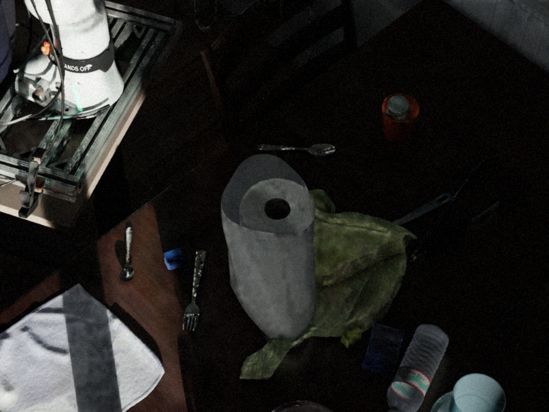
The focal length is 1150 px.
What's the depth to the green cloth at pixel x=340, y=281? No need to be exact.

2.1 m

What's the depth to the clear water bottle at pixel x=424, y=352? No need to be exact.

2.0 m

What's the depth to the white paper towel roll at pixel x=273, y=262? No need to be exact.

1.9 m

